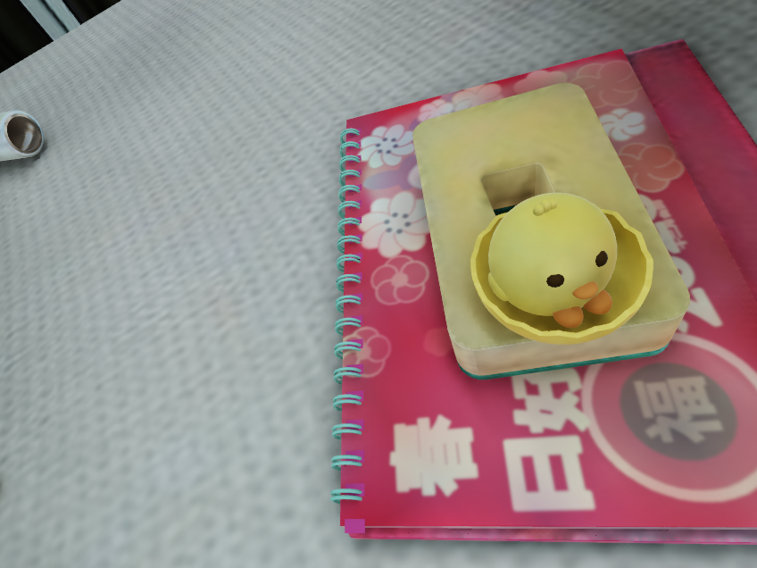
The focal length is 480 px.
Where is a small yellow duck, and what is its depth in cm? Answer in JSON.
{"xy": [555, 249], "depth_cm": 12.3}
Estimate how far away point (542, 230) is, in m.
0.124
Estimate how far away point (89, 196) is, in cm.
34.7
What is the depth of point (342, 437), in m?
0.174
